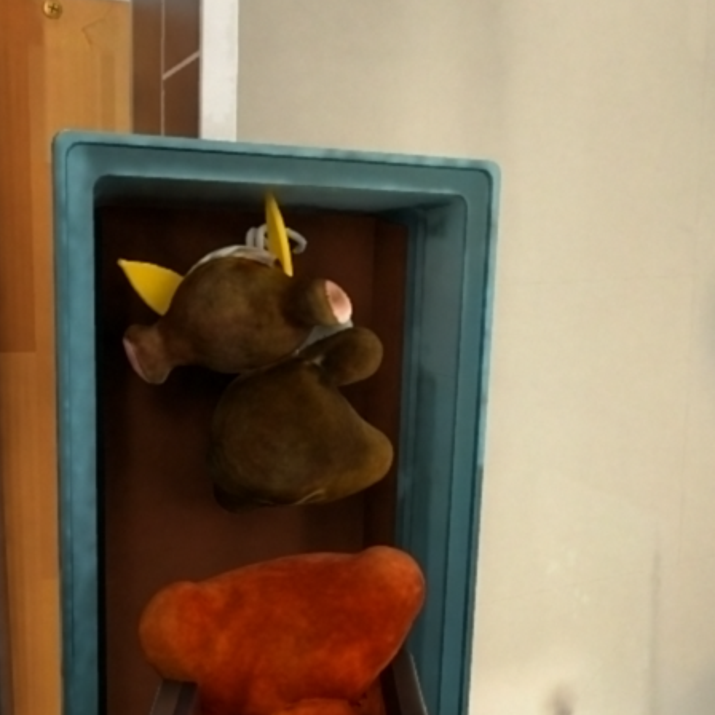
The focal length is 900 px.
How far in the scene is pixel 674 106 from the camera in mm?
1181

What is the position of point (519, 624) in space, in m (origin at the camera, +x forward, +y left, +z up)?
(1.176, -0.210, -0.348)

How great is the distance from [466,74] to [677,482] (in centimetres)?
62.3

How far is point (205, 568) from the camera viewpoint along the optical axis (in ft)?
0.761

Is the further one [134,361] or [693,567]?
[693,567]

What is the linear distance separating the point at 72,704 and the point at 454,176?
0.475ft

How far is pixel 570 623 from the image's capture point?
1.212 metres

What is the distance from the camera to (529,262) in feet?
3.657

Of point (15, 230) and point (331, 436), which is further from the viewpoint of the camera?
point (15, 230)

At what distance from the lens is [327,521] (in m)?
0.245

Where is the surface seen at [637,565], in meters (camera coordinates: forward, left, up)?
(1.251, -0.382, -0.286)

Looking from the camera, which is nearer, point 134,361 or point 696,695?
point 134,361

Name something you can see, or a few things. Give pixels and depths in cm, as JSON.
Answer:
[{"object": "dark orange plush toy", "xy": [297, 616], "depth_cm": 16.2}, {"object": "brown plush toy", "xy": [321, 442], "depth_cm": 19.5}]

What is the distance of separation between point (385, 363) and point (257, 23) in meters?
0.784

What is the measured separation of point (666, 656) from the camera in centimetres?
129.5

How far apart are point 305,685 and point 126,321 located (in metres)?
0.101

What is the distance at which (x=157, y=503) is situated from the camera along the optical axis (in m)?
0.225

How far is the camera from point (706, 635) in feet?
4.344
